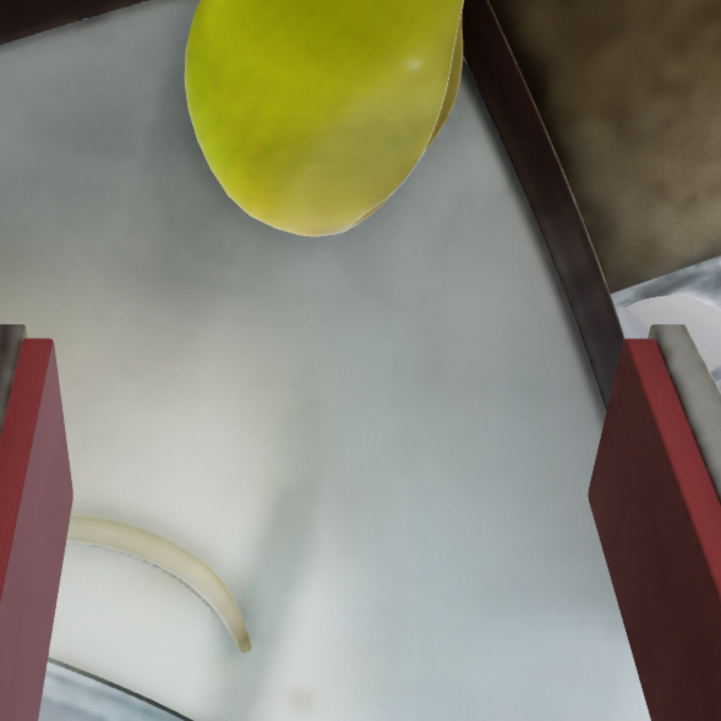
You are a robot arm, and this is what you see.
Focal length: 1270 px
From this vantage point, how far off is the surface at (420,70)?
[A] 17.7 cm
[B] 10.6 cm
Answer: [A]
Estimate depth: the surface at (362,26).
[A] 30.6 cm
[B] 17.7 cm
Answer: [B]
At what distance from the camera does the surface at (615,315) appear?
[A] 52.9 cm
[B] 36.6 cm
[C] 76.4 cm
[D] 25.3 cm
Answer: [D]
What's the 3D distance the surface at (552,716) to the surface at (383,626)?
[A] 7.2 cm
[B] 2.2 cm
[C] 3.3 cm
[D] 4.8 cm
Answer: [D]
